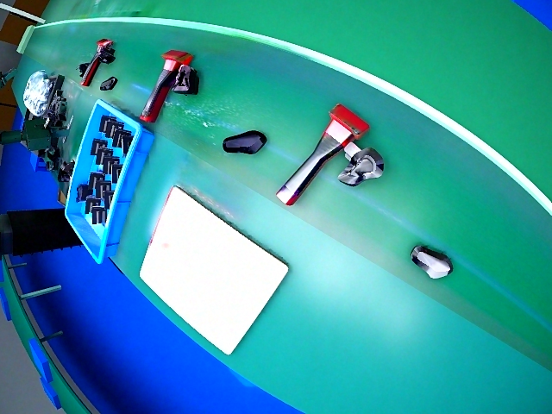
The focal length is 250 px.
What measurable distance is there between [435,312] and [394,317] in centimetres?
9.3

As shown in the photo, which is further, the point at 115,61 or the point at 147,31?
the point at 115,61

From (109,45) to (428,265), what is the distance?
124.1cm

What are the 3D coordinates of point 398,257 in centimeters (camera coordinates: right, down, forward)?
(23.8, 9.8, 43.0)

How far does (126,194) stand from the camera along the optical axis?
0.611 m

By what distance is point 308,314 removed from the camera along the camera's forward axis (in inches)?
19.25

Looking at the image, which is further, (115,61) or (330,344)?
(115,61)

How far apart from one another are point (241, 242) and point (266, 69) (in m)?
0.389

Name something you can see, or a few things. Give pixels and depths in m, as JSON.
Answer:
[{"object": "white board", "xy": [216, 266], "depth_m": 0.531}]

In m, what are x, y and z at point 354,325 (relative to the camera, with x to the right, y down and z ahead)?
(0.164, 0.249, 0.459)

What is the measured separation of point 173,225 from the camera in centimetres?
56.4

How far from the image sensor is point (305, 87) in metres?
0.473

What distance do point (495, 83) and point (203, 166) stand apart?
0.709m

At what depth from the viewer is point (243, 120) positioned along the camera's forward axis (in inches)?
20.40

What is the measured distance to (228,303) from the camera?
0.525 metres

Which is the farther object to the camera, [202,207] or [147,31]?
[147,31]

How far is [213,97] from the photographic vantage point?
0.541 meters

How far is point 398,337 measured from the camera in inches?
16.90
